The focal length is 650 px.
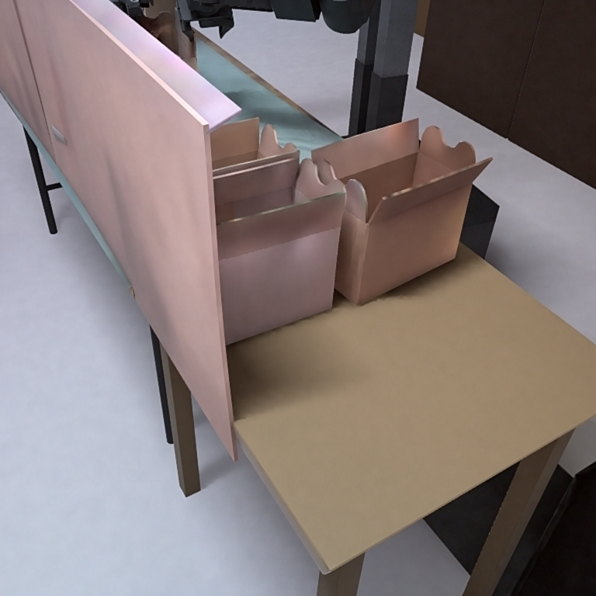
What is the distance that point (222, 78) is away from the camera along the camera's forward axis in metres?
1.679

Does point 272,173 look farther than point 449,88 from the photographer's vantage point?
No

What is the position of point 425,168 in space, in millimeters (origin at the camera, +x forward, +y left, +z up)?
(1019, -201, 204)

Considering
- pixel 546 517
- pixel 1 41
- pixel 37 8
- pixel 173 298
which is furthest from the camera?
pixel 1 41

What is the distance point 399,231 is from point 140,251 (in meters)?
0.361

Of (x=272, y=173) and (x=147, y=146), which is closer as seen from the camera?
(x=147, y=146)

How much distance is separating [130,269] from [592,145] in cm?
199.1

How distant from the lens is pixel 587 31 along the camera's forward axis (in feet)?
7.401

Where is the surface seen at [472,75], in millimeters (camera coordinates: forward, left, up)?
(2768, -744, 949)

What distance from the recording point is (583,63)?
2307 millimetres

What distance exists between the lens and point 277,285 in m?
0.853

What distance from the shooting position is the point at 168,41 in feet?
5.068

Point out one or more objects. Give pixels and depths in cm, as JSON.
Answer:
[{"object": "backdrop panel", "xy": [81, 62], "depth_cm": 83.5}]

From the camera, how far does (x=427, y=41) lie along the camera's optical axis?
293.2cm

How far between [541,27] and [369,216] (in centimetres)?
180.9

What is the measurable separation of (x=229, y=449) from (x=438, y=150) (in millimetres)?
539

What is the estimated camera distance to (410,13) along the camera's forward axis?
5.118 ft

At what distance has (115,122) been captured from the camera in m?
0.784
